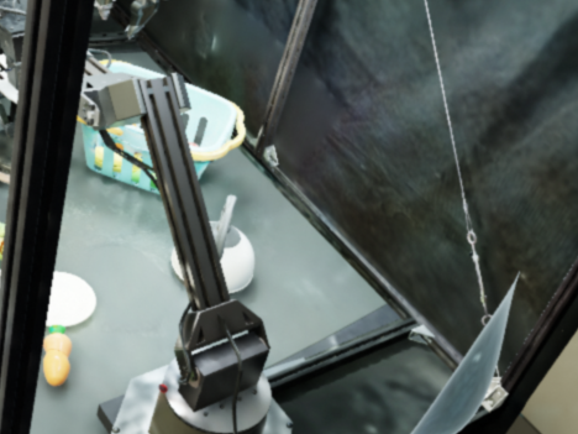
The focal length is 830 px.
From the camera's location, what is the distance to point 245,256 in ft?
3.972

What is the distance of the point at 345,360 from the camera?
1.182 meters

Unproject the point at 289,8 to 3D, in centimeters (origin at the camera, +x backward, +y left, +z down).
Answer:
(-137.9, -0.2, -34.5)

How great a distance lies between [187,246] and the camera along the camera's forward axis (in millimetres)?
890

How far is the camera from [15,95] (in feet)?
3.884

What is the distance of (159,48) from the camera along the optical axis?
1.696 m

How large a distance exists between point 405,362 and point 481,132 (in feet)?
1.154

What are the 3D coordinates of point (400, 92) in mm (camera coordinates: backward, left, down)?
(-1229, -166, -184)

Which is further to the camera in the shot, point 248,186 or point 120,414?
point 248,186

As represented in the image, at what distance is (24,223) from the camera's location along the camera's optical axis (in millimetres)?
397

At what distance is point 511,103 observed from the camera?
3.558 ft

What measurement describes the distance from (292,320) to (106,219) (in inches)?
12.81

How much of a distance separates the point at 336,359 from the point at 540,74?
466mm

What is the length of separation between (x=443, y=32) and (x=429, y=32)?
0.027 meters

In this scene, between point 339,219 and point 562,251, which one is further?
point 339,219

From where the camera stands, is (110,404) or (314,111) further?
(314,111)

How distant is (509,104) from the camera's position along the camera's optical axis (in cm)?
108.8
